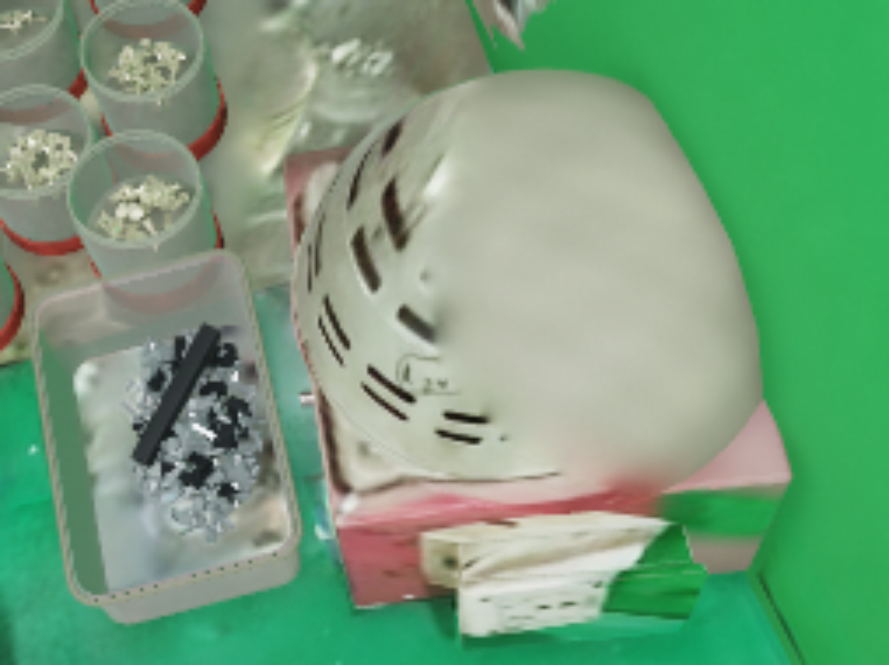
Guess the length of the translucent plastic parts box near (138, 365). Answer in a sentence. The object referred to as the translucent plastic parts box near (138, 365) is roughly 19.1 cm long.
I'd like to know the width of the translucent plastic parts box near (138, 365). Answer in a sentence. The width of the translucent plastic parts box near (138, 365) is 12.4 cm.
